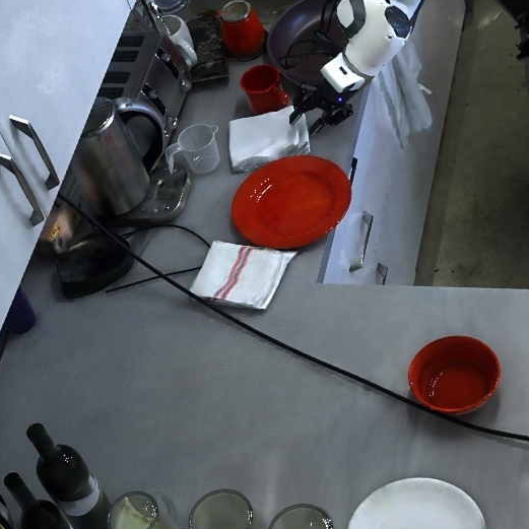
Q1. Can you tell me whether the steel electric kettle at x=104, y=191 or the drawer at x=393, y=260 is closer to the camera?
A1. The steel electric kettle.

Q2. Give me the width of the red plate at x=288, y=204, please. Answer in cm.
A2. 26 cm.

Q3. Before I do anything, I need to know how wide the red bowl at x=471, y=382 is. Answer in cm.
A3. 16 cm.

Q4. From the camera's point of view, which is nearer: the red plate at x=288, y=204 or the red bowl at x=471, y=382?
A4. The red bowl.

